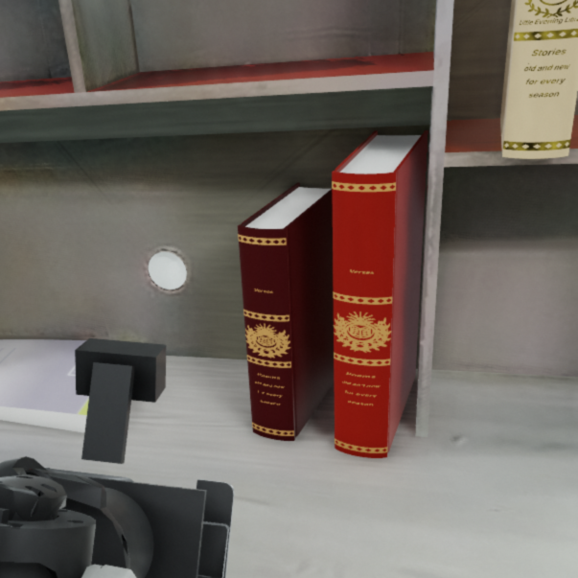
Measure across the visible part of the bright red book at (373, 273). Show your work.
Physical size ≈ 30.6 cm
Opposite edges: (364, 457), (380, 135)
Apparent size = √((380 - 364)² + (457 - 135)²) = 322 px
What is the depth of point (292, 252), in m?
0.638
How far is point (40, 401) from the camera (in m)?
0.794
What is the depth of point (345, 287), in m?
0.610
